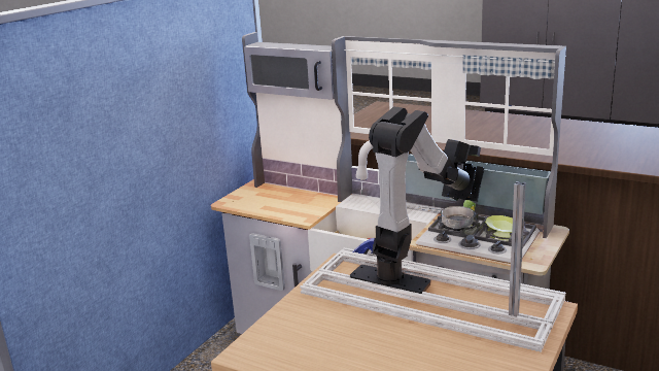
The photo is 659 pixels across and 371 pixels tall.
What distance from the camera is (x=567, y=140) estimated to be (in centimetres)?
229.2

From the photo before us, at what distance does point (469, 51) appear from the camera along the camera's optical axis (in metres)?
1.98

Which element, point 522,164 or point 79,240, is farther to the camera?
point 522,164

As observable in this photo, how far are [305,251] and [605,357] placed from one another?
3.366 ft

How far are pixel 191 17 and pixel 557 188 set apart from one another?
124.2 cm

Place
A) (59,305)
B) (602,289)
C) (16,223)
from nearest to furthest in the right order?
(16,223)
(59,305)
(602,289)

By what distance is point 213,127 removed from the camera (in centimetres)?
234.8

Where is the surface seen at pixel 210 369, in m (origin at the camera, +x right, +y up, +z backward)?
(-0.402, -0.621, -2.379)

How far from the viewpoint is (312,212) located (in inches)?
87.93

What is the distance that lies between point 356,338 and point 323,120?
2.922 feet

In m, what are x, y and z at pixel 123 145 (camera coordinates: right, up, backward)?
(-0.589, 0.113, -2.007)

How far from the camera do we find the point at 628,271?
6.972ft

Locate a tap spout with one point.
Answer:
(361, 158)

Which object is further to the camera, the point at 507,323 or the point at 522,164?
the point at 522,164

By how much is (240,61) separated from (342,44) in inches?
17.15

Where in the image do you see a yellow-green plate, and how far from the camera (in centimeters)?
[501, 225], 199.1 centimeters

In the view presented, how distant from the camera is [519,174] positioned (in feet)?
6.54

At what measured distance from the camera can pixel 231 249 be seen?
2.36m

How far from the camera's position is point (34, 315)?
1824 millimetres

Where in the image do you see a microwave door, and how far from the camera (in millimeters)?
[310, 66], 2177 millimeters
